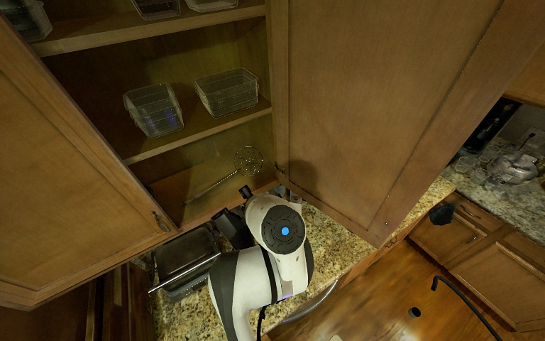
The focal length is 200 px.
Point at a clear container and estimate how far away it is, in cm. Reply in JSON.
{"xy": [232, 84], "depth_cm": 71.7}
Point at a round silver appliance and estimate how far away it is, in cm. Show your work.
Pixel: (520, 163)
Edges: (510, 154), (514, 185)
Size in pixels = sqrt((514 - 510)^2 + (185 - 154)^2) = 31 px
True size ≈ 21.5 cm
Depth = focal length * true size / size in pixels = 200 * 21.5 / 31 = 138.7 cm
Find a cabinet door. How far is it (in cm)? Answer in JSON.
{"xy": [522, 295], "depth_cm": 134.9}
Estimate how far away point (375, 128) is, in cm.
43.6
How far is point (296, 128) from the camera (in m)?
0.609
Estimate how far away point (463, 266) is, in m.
1.618
